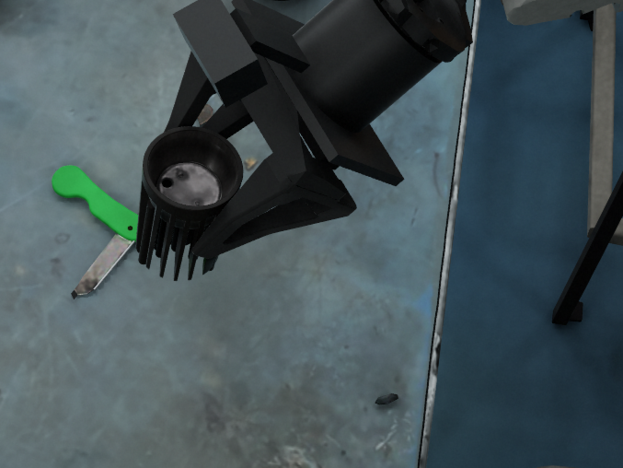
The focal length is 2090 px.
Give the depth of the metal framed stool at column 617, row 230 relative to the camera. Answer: 2.031 meters
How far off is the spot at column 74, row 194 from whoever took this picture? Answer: 1.188 meters
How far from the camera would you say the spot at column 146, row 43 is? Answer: 1.247 meters
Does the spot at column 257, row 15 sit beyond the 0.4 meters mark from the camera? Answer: Yes
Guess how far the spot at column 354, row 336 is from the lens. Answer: 1.157 meters
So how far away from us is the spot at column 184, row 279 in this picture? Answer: 1.169 meters
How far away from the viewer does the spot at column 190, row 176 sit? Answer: 1.040 meters
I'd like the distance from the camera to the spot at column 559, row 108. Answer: 2.261 meters
